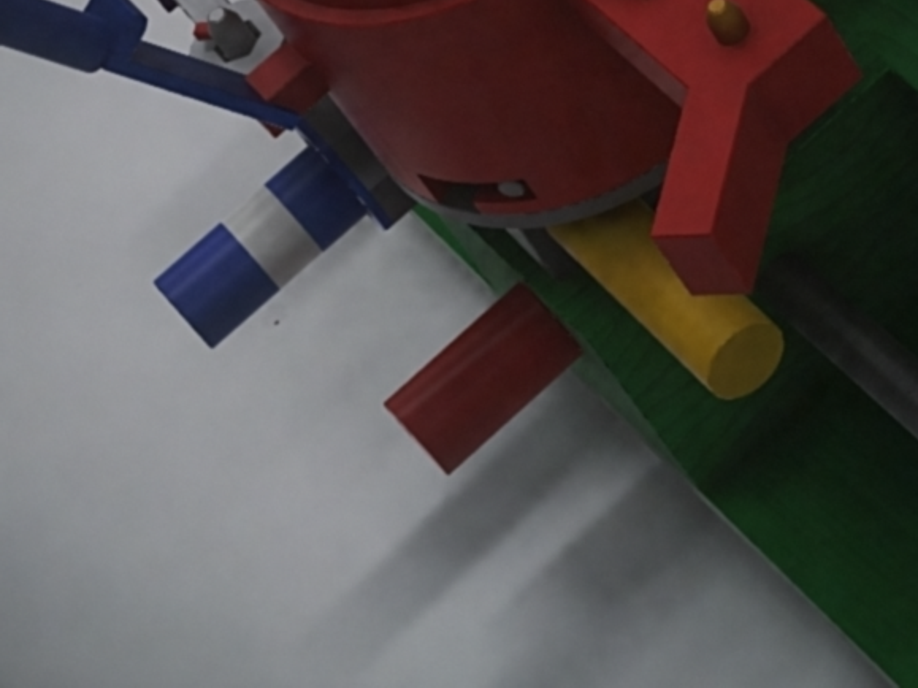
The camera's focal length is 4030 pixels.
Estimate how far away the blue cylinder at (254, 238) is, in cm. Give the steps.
True size ≈ 1.6 cm
Opposite edges: (231, 212), (290, 280)
Apparent size = √((290 − 231)² + (280 − 212)²) = 90 px
Depth = focal length × true size ÷ apparent size = 4030 × 1.6 ÷ 90 = 71.6 cm
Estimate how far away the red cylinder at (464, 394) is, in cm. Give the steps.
True size ≈ 3.3 cm
Opposite edges: (413, 441), (553, 315)
Apparent size = √((553 − 413)² + (441 − 315)²) = 188 px
Depth = focal length × true size ÷ apparent size = 4030 × 3.3 ÷ 188 = 70.7 cm
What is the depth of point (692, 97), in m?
0.592
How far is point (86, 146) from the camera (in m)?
0.855
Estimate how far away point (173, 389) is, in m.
0.805
